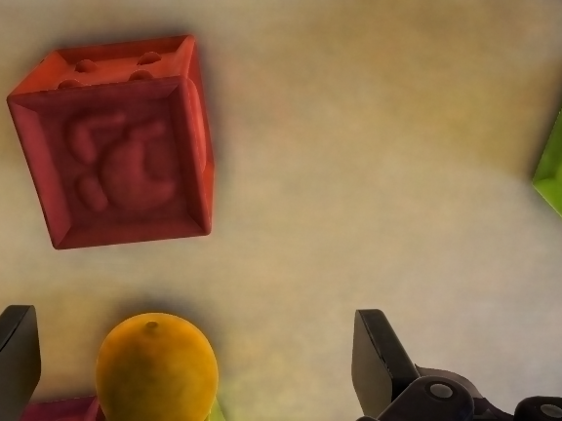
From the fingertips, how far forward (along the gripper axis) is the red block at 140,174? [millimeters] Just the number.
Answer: 31
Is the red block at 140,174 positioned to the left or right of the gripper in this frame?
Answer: left
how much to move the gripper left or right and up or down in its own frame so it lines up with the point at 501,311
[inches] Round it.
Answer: 5 to the right; 2 down
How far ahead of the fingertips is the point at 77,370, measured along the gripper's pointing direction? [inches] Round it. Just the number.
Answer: 5
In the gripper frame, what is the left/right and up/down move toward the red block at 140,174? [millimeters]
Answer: 19 to the left; 35 up
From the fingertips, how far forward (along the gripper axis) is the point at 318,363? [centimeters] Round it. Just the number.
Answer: 11
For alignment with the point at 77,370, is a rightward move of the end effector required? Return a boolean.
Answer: False
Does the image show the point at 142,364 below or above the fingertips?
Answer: Below
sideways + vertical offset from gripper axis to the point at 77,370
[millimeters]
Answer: 66 to the left; 85 down
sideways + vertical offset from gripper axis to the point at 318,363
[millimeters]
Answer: 54 to the right; 80 down
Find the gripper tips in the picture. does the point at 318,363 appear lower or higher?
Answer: Lower
